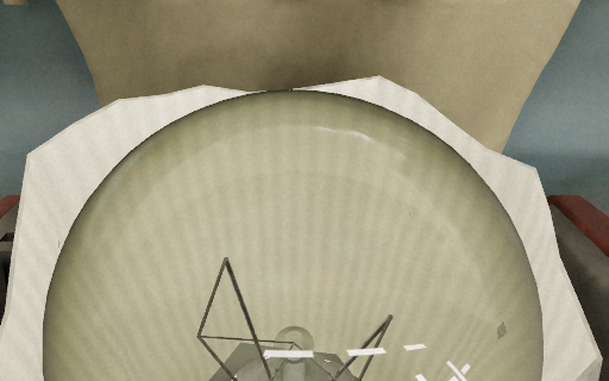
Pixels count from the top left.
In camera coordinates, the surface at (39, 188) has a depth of 2.4 in.
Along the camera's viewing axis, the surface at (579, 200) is 2.8 in out.
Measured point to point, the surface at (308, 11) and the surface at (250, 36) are 0.5 in apart.
